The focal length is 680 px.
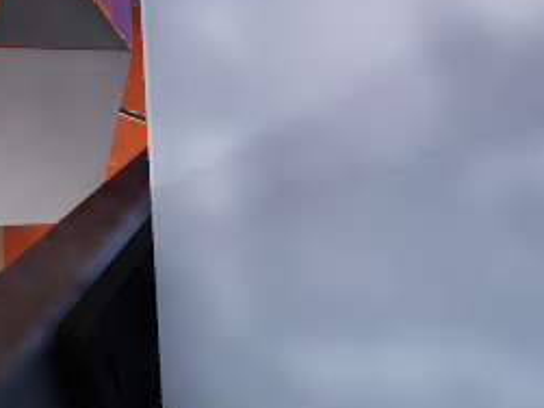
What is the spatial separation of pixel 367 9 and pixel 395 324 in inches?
0.79

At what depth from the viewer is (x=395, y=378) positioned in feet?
0.144

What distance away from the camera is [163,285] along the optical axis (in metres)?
0.047

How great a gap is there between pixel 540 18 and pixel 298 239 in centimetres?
2.1

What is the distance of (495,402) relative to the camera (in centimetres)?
4.2

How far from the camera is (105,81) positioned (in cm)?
43.2

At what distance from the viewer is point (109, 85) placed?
0.434 meters

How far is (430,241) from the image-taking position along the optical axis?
42 mm

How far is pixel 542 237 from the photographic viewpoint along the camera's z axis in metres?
0.040

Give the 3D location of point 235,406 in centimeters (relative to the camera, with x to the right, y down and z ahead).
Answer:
(-0.2, 1.4, 4.7)

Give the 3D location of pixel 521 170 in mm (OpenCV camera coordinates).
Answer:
(16, -2, 40)

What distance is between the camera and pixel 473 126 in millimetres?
41

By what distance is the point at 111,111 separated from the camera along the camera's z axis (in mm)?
446

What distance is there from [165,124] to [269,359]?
1.7cm

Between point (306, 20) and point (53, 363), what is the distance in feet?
0.083

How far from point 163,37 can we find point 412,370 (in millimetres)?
27

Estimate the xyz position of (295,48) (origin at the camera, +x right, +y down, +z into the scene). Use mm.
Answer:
(2, -10, 43)
